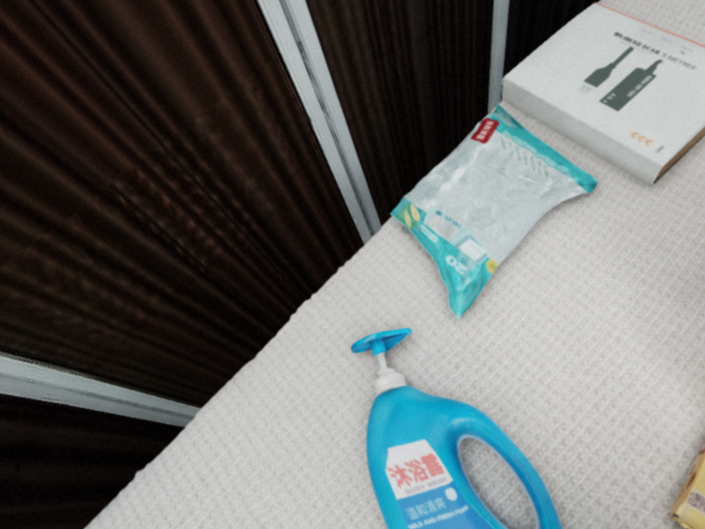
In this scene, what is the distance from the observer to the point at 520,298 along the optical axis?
1.580 feet

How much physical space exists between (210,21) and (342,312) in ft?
1.121

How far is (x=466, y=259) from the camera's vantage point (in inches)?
19.13

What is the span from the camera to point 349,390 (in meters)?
0.483

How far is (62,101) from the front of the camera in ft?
1.351

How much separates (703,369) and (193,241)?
0.607 m

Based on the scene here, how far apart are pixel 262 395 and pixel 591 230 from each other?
0.409 metres

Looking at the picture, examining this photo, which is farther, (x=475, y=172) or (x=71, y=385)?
(x=71, y=385)

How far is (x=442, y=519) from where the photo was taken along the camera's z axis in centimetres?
36.1

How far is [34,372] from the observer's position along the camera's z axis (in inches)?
23.70

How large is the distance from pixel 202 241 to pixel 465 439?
43.8 centimetres

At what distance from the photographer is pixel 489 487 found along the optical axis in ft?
1.371

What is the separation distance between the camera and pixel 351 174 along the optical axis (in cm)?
75.9

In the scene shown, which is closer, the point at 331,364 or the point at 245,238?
the point at 331,364

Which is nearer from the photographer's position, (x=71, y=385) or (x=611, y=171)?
(x=611, y=171)

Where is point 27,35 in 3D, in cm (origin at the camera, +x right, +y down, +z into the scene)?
(-27.0, -19.1, 36.0)

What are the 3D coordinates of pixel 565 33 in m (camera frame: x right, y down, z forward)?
(0.278, -0.303, 0.566)
